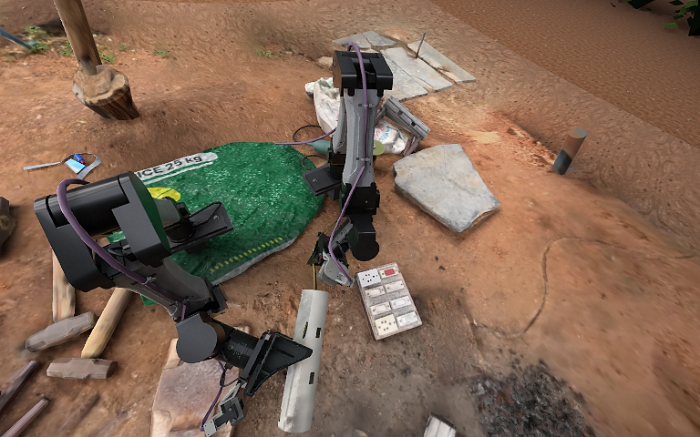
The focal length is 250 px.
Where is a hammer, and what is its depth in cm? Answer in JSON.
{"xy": [102, 370], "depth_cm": 53.6}
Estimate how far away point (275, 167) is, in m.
0.95
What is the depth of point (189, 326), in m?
0.39
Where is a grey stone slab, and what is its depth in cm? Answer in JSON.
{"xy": [429, 172], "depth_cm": 101.1}
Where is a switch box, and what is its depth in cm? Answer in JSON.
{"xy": [380, 306], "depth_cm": 68.9}
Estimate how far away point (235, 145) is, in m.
0.97
